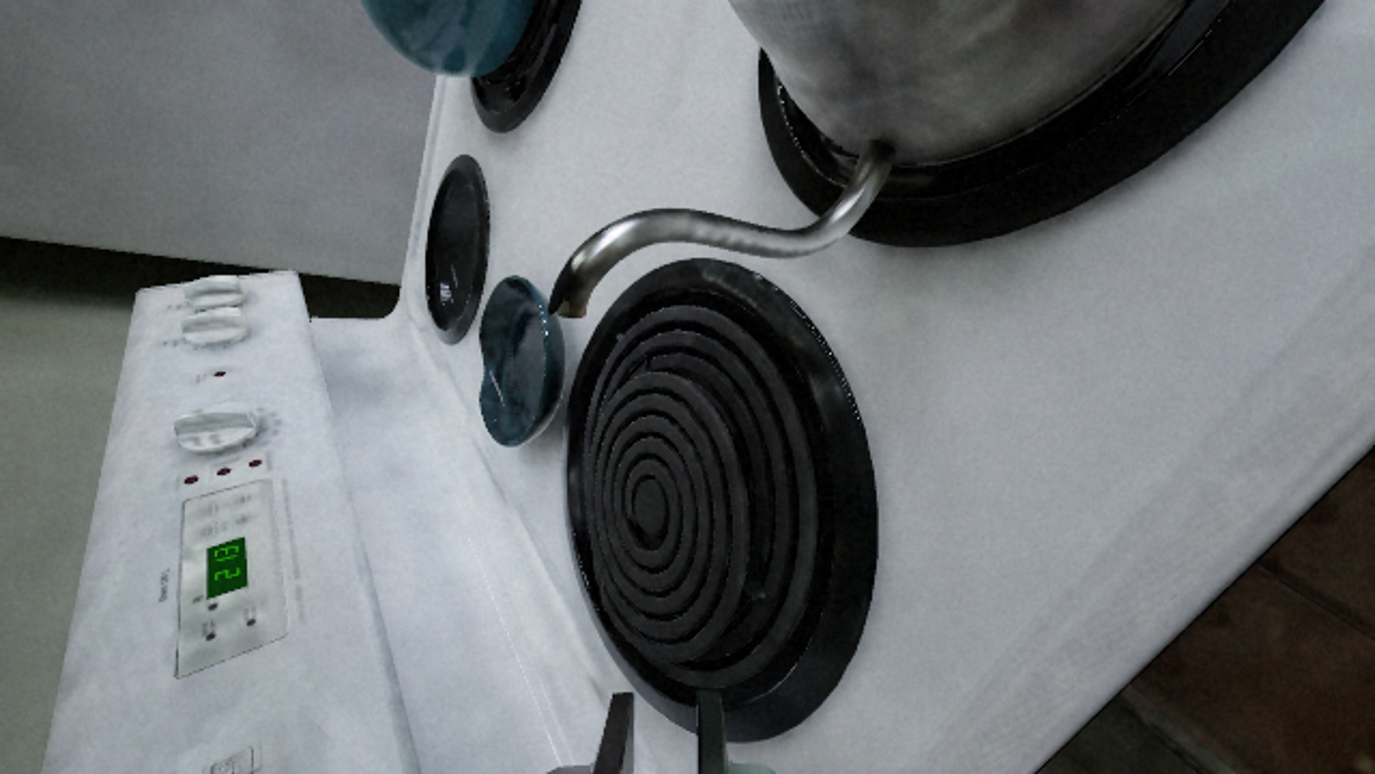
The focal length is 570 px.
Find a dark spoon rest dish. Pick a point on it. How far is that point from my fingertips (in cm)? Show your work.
Where the fingertips would meet: at (665, 726), depth ~ 16.0 cm
Dark spoon rest dish: at (520, 364), depth ~ 44.7 cm
Forward = object depth - fingertip depth = 44.7 - 16.0 = 28.7 cm
Right of the fingertips ~ -12.4 cm
Down from the fingertips ~ -11.3 cm
Total distance = sqrt(forward**2 + right**2 + down**2) = sqrt(28.7**2 + (-12.4)**2 + (-11.3)**2) = 33.2 cm
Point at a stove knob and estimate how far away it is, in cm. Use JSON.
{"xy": [196, 435], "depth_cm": 41.7}
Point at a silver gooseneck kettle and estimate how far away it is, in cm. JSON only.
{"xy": [942, 54], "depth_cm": 14.5}
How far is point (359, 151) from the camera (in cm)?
81.3
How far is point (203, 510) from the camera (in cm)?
37.4
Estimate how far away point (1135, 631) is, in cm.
15.0
